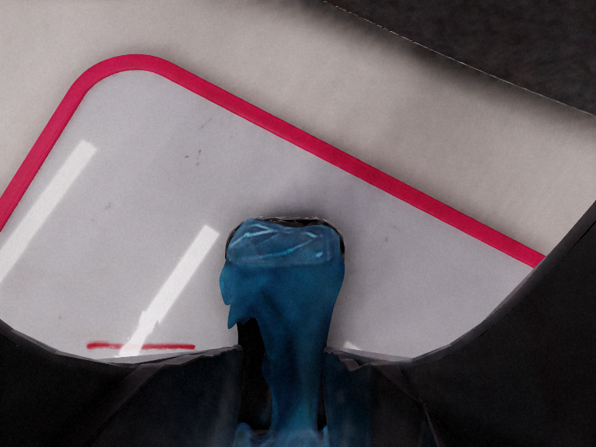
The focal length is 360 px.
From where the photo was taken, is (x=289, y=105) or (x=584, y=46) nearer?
(x=584, y=46)

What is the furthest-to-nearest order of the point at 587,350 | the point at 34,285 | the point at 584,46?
the point at 34,285, the point at 584,46, the point at 587,350

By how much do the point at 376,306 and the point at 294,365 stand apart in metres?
0.04

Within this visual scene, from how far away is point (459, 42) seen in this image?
105 millimetres

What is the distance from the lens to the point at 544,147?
134 millimetres

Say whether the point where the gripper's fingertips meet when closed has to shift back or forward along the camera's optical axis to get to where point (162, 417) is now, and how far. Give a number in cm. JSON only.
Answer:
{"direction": "back", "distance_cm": 5.6}

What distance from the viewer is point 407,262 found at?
123mm

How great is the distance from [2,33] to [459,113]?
16.9 centimetres

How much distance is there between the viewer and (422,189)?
131 mm

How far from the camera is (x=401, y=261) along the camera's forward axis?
123 millimetres

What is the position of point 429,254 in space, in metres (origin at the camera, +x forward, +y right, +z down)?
(0.123, 0.044, 0.010)

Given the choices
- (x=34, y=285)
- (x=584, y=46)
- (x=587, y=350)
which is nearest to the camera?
(x=587, y=350)

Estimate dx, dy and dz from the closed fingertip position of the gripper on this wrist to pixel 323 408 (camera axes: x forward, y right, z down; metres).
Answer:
(0.003, 0.012, 0.021)

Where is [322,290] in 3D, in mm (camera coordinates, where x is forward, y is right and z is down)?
(102, 7, 19)

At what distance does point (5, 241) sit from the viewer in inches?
4.68

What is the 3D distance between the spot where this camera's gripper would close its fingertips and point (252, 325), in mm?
10

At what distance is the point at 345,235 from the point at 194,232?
51 millimetres

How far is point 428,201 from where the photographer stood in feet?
0.41

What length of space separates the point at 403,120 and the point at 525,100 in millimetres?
47

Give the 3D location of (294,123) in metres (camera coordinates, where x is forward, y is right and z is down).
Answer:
(0.132, -0.001, -0.036)

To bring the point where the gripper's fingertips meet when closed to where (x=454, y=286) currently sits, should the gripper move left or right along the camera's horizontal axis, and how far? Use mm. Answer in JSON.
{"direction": "right", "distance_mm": 57}

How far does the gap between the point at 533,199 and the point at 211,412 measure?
0.13m

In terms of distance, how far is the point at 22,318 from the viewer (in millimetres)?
117

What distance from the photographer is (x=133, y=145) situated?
12.4 cm

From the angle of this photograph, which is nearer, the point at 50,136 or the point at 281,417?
the point at 281,417

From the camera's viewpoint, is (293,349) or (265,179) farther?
(265,179)

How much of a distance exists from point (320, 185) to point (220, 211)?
0.115 ft
